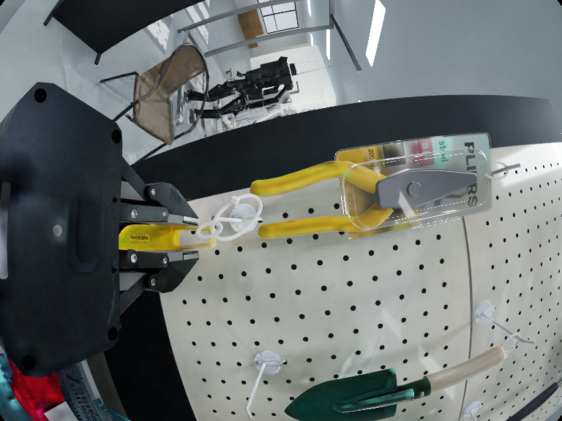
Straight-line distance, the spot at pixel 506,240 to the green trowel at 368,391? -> Approx. 0.263 metres
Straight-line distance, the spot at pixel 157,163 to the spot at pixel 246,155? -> Approx. 0.158 metres
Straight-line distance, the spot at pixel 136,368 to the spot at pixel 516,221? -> Approx. 0.684 metres
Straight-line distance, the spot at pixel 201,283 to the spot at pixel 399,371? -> Approx. 0.270 metres
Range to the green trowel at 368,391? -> Approx. 0.149 metres
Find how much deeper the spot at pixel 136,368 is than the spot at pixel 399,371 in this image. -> Approx. 0.113 metres
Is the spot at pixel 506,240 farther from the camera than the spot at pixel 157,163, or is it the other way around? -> The spot at pixel 157,163
